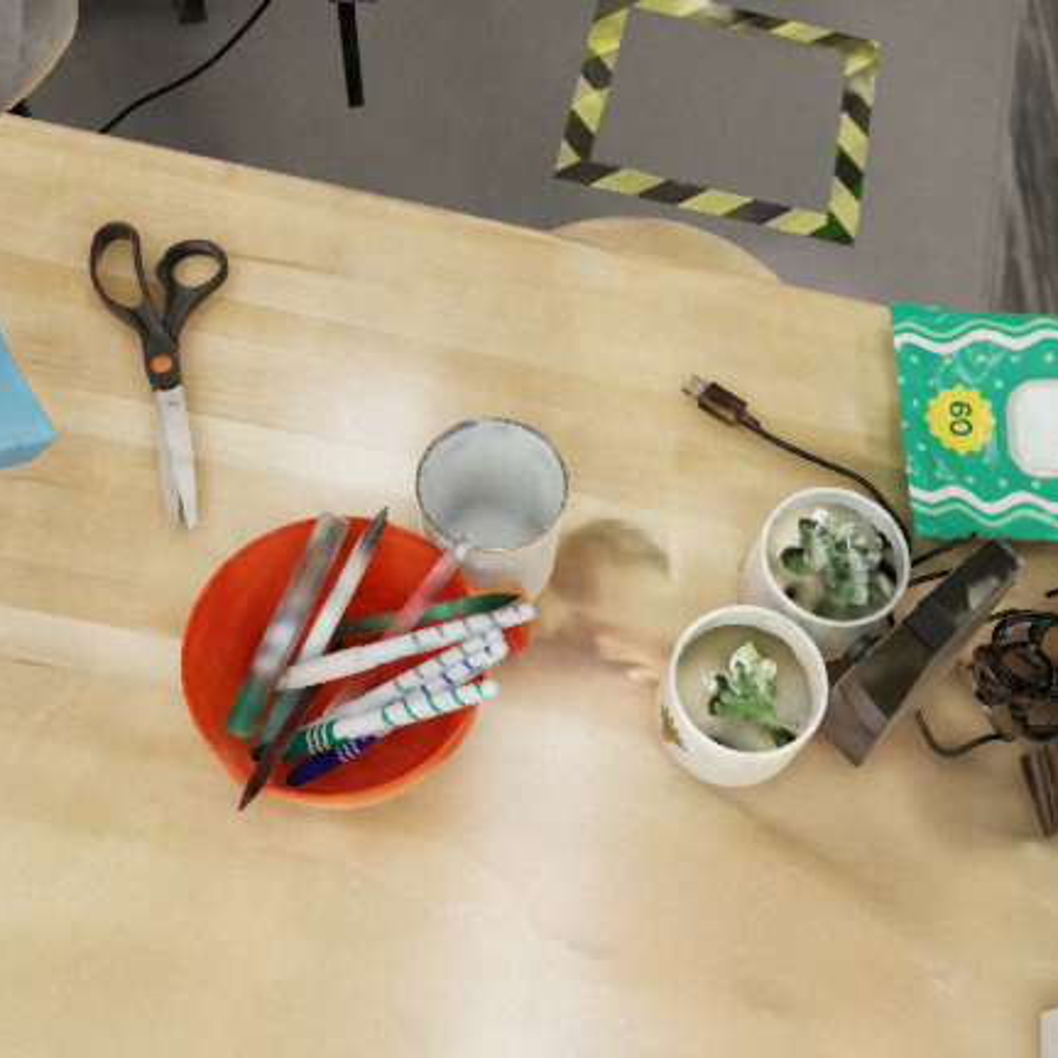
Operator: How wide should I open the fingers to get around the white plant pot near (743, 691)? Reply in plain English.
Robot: I'd put it at 7.9 cm.
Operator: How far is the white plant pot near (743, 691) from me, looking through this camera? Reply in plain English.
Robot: It's roughly 67.6 cm from the lens.
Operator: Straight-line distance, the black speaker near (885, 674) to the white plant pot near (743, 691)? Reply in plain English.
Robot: It's about 8.3 cm.
